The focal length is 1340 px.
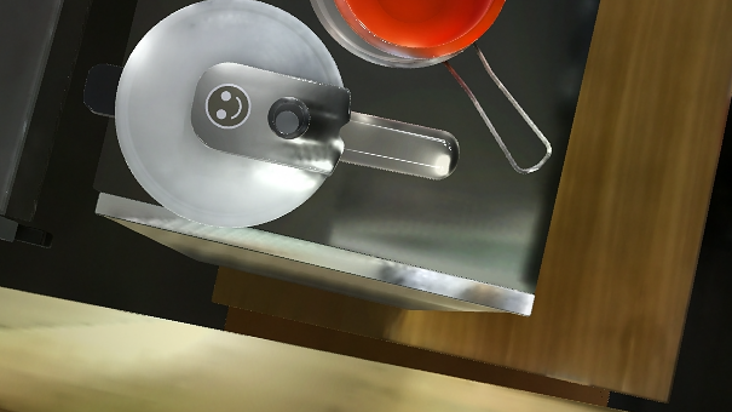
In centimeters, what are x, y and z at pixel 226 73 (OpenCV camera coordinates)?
(-7.7, -7.3, 74.3)

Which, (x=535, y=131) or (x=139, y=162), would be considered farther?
(x=535, y=131)

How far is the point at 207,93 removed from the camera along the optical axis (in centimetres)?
74.2

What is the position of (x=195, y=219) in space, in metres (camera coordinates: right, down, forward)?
(-0.096, 0.008, 0.756)

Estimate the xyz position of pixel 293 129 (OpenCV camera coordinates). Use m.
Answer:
(-0.040, -0.042, 0.740)

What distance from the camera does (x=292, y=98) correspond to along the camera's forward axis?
741 millimetres

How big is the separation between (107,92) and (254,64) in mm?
88

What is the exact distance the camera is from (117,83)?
30.23 inches

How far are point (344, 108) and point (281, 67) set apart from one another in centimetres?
4.3

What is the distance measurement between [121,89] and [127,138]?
0.093ft

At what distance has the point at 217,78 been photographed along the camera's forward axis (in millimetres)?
743

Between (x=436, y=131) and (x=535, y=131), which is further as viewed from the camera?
(x=535, y=131)

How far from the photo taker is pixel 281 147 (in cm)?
74.3

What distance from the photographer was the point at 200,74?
2.471 ft

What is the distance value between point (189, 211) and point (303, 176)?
0.067 metres

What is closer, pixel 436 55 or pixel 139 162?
pixel 139 162

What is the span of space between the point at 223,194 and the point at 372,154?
3.42 inches

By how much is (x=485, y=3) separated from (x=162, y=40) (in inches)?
8.04

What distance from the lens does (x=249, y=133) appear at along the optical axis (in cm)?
74.2

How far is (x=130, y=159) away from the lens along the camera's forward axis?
75.5cm

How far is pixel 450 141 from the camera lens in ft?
2.489
